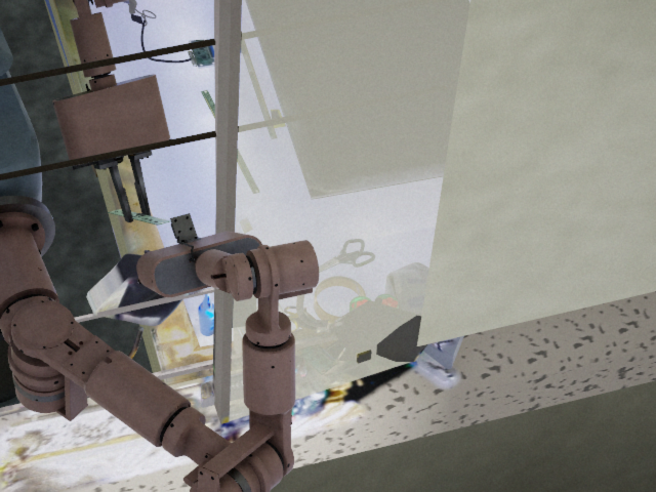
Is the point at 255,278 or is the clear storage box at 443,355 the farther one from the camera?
clear storage box at 443,355
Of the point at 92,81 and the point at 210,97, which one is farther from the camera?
point at 210,97
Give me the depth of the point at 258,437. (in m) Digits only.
2.58
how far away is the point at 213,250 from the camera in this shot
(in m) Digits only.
2.58
